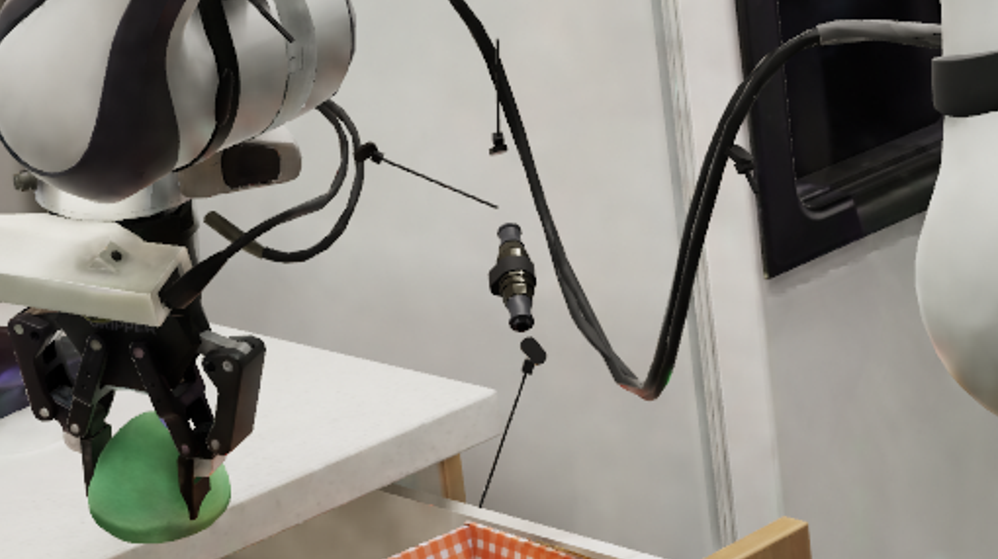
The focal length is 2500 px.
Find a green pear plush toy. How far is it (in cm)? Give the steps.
Pixel: (137, 456)
Endpoints: (104, 451), (205, 529)
Size in the image = sqrt((205 - 104)^2 + (529 - 451)^2) = 128 px
True size ≈ 6.7 cm
Distance = focal length * true size / size in the image = 2500 * 6.7 / 128 = 130.9 cm
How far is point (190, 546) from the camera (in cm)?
142.5
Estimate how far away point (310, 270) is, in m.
1.805
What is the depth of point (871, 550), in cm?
159.0
